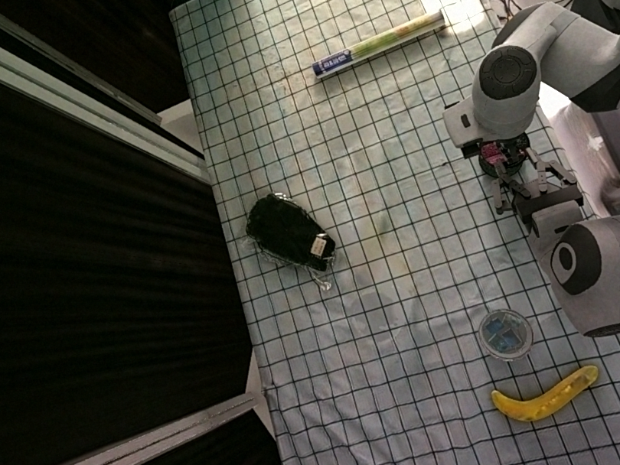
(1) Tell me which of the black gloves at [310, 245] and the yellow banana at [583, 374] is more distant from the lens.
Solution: The black gloves.
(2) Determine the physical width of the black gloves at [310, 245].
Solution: 137 millimeters.
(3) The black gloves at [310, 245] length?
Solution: 231 millimeters.
